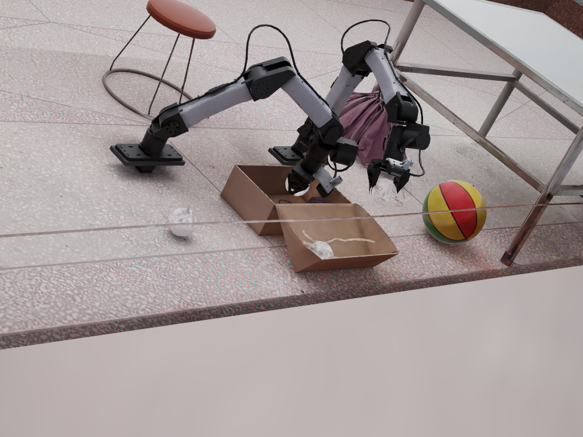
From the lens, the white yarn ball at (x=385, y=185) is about 3.1 metres away.
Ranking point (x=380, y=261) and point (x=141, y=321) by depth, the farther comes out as point (x=380, y=261).
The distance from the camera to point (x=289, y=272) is 2.9 metres.
